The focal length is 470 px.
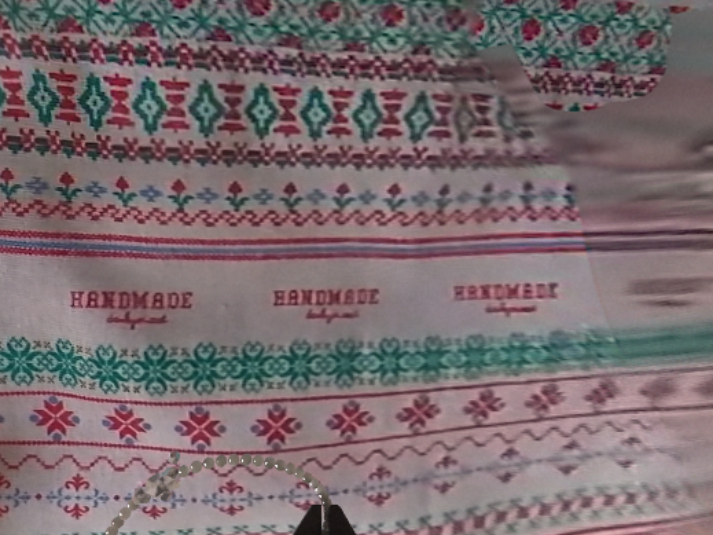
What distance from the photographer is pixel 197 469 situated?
0.119 meters

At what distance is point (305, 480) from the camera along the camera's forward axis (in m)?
0.131

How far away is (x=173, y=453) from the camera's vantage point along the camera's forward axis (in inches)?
4.61

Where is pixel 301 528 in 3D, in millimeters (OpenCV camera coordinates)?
(-14, 69, 118)

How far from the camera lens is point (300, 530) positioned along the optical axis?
117mm

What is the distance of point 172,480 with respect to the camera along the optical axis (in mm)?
116

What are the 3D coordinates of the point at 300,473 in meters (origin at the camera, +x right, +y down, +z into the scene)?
(-0.016, 0.060, 0.129)

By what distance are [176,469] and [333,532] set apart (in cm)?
4.4

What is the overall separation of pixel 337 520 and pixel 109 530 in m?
0.060

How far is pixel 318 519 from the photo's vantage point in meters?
0.125

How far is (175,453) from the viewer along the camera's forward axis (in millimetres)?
117

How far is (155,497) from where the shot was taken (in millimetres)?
115

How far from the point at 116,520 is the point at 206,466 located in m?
0.027

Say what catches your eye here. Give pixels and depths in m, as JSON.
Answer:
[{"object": "white pearl bracelet", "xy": [169, 480], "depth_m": 0.116}]

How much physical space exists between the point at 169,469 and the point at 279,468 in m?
0.029
